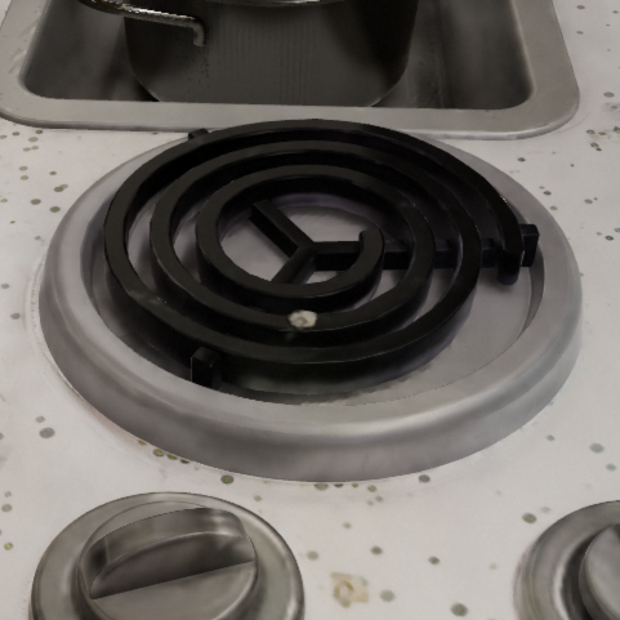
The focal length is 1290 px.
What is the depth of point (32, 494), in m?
0.277
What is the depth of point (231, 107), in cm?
39.1
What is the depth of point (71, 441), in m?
0.289
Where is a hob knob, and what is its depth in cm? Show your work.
Position in the image: (163, 560)
Opposite edges: (76, 576), (259, 576)
Size in pixels = 259 − 76 = 183 px
Actual size ≈ 3.5 cm
Distance = focal length × actual size ÷ size in pixels = 1290 × 3.5 ÷ 183 = 24.7 cm
